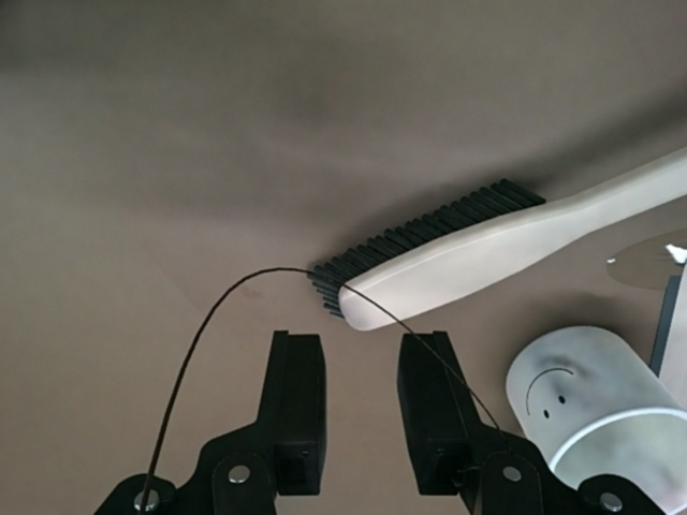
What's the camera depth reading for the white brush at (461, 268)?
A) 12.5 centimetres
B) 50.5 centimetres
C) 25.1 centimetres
C
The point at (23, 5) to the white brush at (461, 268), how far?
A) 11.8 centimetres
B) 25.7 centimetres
B
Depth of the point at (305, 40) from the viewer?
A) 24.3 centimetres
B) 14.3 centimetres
A
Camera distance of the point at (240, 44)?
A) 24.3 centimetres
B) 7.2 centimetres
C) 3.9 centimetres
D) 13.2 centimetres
A
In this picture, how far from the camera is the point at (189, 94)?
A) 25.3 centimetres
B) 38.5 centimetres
A
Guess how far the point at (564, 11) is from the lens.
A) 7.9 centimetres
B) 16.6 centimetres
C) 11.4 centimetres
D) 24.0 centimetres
D
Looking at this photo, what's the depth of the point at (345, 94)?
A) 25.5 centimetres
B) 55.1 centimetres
A
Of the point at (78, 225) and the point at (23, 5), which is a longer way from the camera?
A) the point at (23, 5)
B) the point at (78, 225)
B
